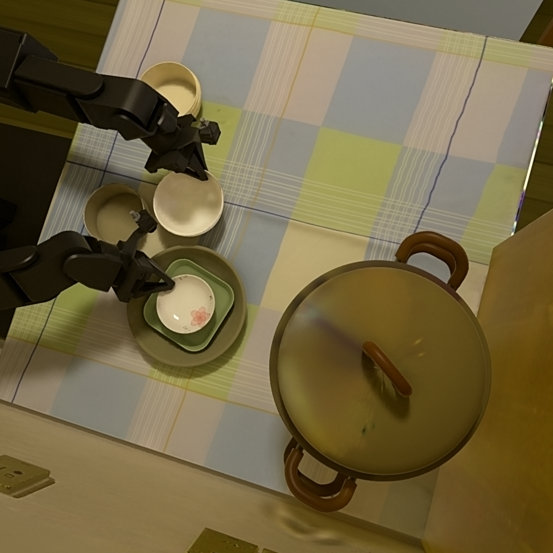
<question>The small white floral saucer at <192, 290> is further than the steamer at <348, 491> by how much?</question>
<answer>0.243 m.</answer>
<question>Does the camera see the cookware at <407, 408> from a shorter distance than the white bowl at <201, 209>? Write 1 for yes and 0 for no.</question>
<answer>1</answer>
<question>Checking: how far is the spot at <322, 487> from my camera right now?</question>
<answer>0.724 m.</answer>
